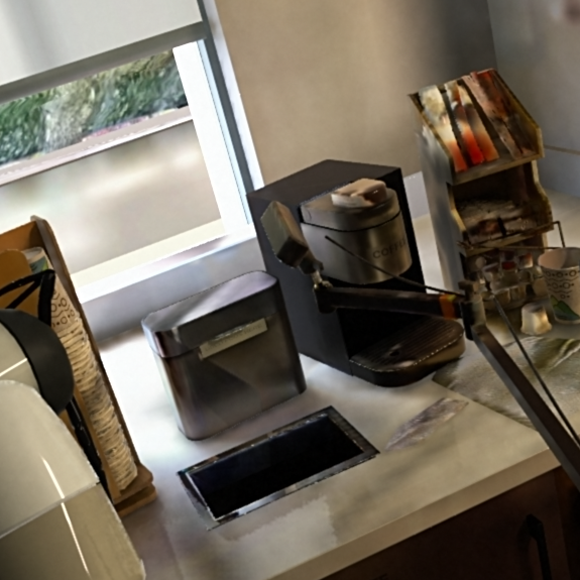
1. Give me the range from the camera to the metal canister at (205, 357). Tell me briefly.
It's 4.9 feet away.
2. Between the point at (332, 296) and the point at (338, 412), what's closest to the camera? Tell me briefly.
The point at (332, 296) is closer to the camera.
3. Find the distance between the point at (421, 126) and the camera. Tell me briefly.
About 5.5 feet from the camera.
4. Depth reading at the point at (439, 47)? Tell me briefly.
The point at (439, 47) sits about 7.2 feet away.
5. Looking at this photo, what's the depth of the point at (504, 90)? Tell me briefly.
About 5.4 feet from the camera.
